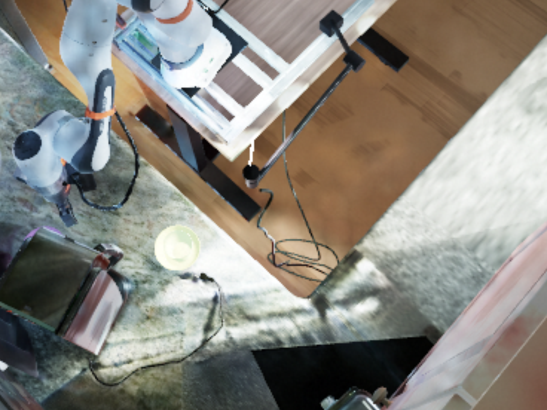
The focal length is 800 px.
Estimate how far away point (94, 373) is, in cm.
201.7
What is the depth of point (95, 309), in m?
1.851
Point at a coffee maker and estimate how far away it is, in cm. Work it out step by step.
Location: (79, 303)
Edge pixels: (43, 328), (84, 245)
Size in pixels = √((84 - 43)² + (328 - 245)²) = 93 px
Actual size ≈ 20.0 cm
Distance from the camera = focal length · actual size / size in pixels = 800 · 20.0 / 93 = 172.0 cm
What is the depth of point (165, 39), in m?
2.164
